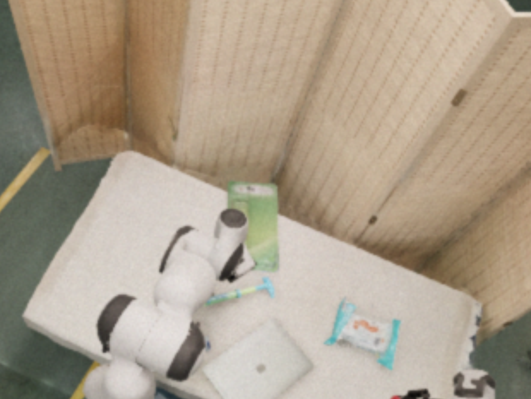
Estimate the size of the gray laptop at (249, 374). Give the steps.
True span ≈ 30.0 cm
Edge pixels: (221, 397), (292, 340)
Span in pixels = √((292 - 221)² + (397 - 340)²) = 91 px
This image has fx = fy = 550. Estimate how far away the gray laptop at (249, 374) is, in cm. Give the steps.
Distance from the camera = focal length · true span / span in pixels = 550 · 30.0 / 91 = 181.3 cm
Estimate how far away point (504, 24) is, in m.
1.244
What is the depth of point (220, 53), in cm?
175.2
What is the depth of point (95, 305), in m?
1.782
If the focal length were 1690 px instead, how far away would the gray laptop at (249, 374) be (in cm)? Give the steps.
Distance from the camera = focal length · true span / span in pixels = 1690 · 30.0 / 91 = 557.1 cm
